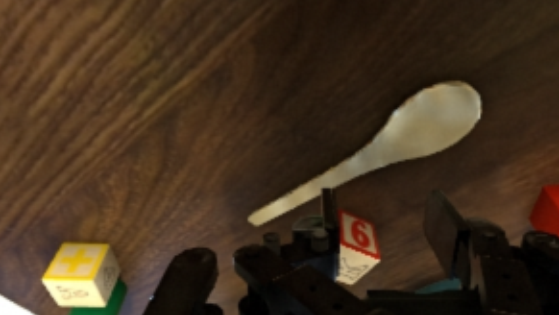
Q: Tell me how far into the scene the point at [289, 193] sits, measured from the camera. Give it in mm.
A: The range from the camera to the point at [289, 193] is 216 millimeters.
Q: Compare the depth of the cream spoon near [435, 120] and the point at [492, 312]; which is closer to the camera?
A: In the comparison between the cream spoon near [435, 120] and the point at [492, 312], the closer to the camera is the point at [492, 312].
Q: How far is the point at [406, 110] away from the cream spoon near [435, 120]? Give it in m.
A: distance from the point at [406, 110] to the cream spoon near [435, 120] is roughly 0.020 meters
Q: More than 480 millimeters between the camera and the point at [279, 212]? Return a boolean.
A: False
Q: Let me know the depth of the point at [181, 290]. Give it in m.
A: The point at [181, 290] lies at roughly 0.100 meters from the camera.
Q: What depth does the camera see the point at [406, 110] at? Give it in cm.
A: The point at [406, 110] is at a depth of 17.6 centimeters.
